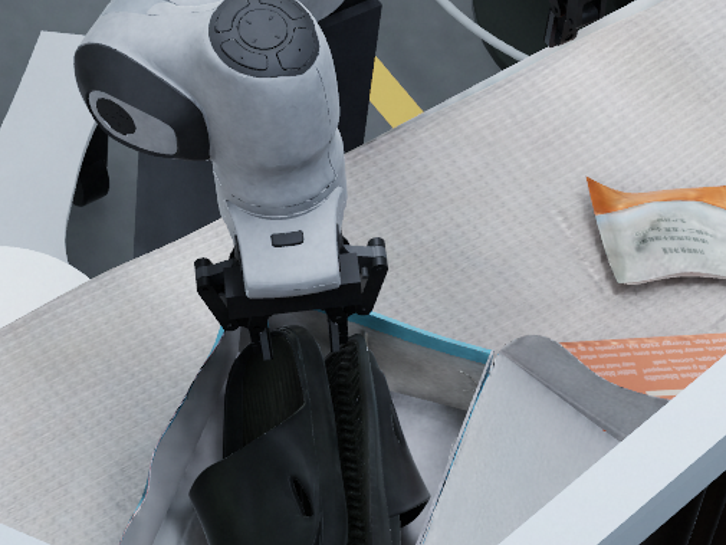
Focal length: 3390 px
(1) What's the distance to the surface at x=200, y=69 from the camera position (metres)?
Solution: Approximately 2.17 meters.
(2) nearer the camera? the surface at x=416, y=141 or the surface at x=246, y=275
Solution: The surface at x=246, y=275.
(3) At what distance from the camera does the surface at x=656, y=399 appear (metres)?
Solution: Approximately 2.45 meters.
(4) Distance of the surface at x=135, y=514 from the lens (metres)?
Solution: Approximately 2.34 meters.
(5) Distance of the surface at x=79, y=331 from the lens (metres)?
Solution: Approximately 2.56 meters.
